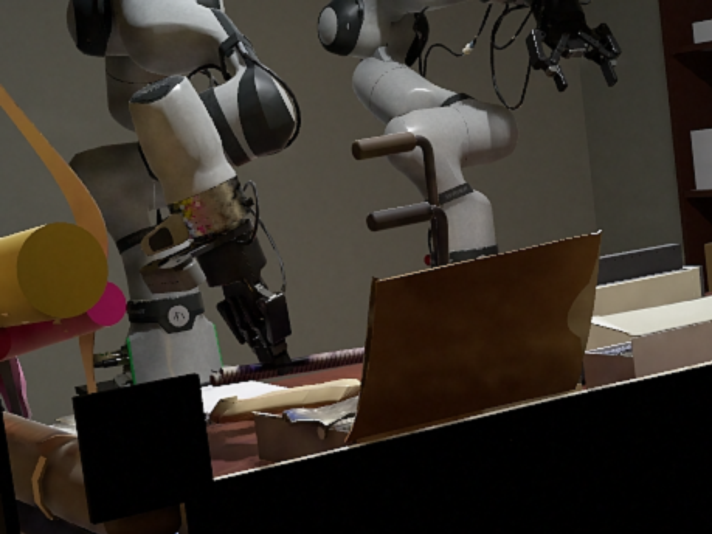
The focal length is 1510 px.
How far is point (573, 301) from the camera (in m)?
1.62
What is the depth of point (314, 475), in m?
1.41
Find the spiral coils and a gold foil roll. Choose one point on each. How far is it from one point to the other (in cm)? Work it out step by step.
Spiral coils: pixel (298, 364), depth ≈ 178.7 cm
Gold foil roll: pixel (39, 261), depth ≈ 131.0 cm
Gap across the image ≈ 22.3 cm
Depth gap = 178.7 - 131.0 = 47.7 cm
Straight-line distance = sqrt(gap across the image^2 + depth gap^2) = sqrt(22.3^2 + 47.7^2) = 52.7 cm
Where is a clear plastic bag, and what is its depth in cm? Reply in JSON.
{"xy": [311, 416], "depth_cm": 159.1}
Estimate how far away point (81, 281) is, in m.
1.33
